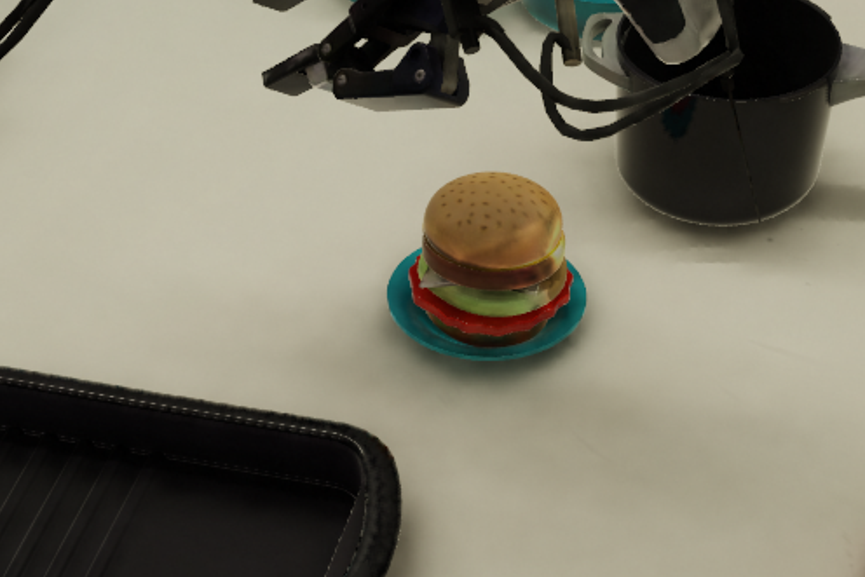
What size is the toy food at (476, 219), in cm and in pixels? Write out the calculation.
True size ≈ 6.6 cm
Edge pixels: (424, 219), (563, 219)
Size in pixels = 563 − 424 = 139 px
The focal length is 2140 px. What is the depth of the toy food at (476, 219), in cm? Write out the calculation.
Depth = focal length × true size / size in pixels = 2140 × 6.6 / 139 = 101.6 cm
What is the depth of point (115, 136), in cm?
116.7
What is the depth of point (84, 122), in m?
1.18
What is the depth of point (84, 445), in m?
0.99
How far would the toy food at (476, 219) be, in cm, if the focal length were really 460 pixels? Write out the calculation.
Depth = focal length × true size / size in pixels = 460 × 6.6 / 139 = 21.8 cm
